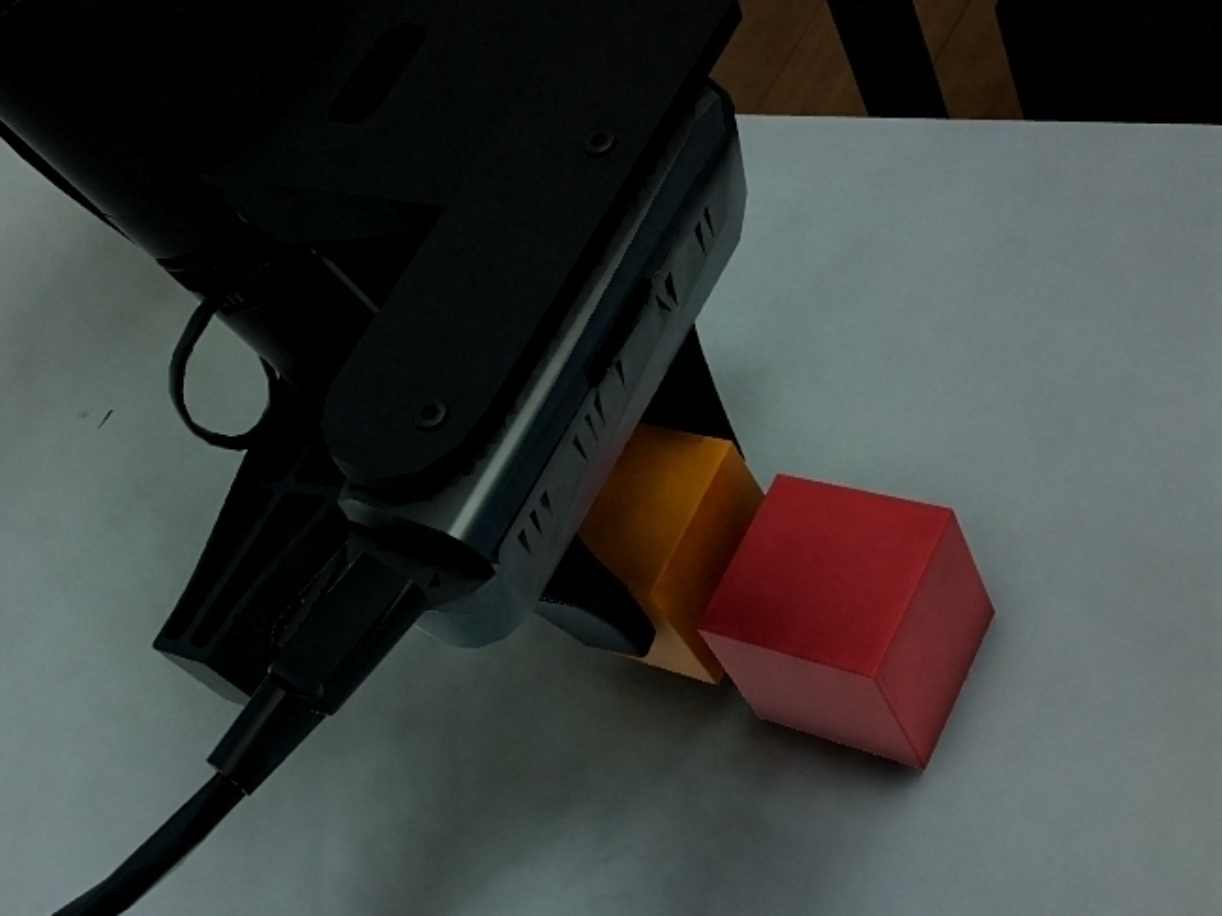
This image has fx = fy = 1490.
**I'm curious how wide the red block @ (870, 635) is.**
56 mm

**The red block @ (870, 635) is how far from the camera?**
284 mm

